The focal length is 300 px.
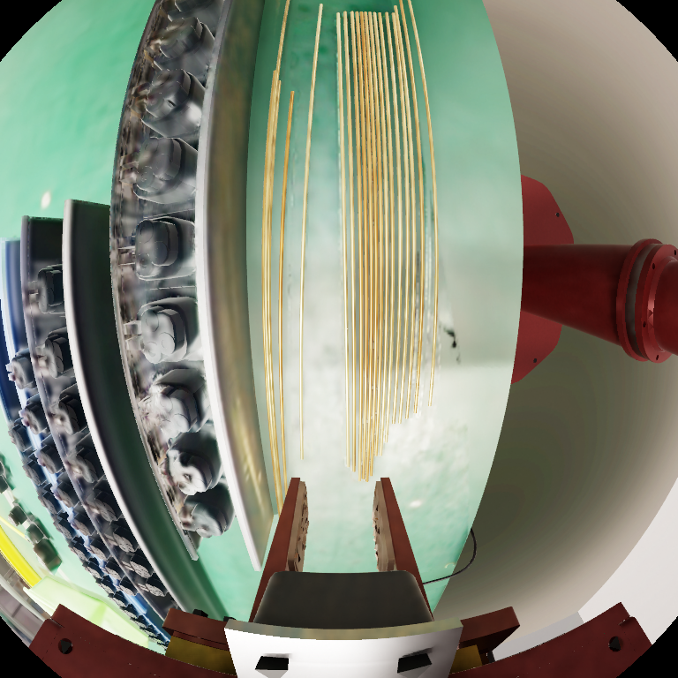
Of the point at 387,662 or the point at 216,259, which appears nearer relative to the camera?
the point at 387,662

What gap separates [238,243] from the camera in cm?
16.3

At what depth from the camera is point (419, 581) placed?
0.203 feet

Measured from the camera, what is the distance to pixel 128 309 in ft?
0.445

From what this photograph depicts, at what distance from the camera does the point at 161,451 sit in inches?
6.33

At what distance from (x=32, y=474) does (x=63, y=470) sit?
67mm

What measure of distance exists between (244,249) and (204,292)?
0.063m

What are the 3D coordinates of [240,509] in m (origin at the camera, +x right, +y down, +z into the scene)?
(-0.059, 0.102, 0.155)

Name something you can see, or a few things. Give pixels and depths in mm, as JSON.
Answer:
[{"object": "black rail", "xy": [182, 313], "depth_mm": 132}, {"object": "brass rod", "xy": [304, 225], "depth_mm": 173}]

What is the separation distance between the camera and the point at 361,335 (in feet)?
0.623

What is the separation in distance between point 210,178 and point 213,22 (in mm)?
129

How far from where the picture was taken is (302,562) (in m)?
0.085

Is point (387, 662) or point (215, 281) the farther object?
point (215, 281)

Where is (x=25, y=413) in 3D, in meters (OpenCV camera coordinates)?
(-0.262, 0.062, 0.148)

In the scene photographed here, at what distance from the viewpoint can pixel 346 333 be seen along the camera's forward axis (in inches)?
7.46

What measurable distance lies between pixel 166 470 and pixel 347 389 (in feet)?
0.416

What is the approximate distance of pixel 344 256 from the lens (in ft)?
0.583

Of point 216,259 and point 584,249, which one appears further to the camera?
point 584,249
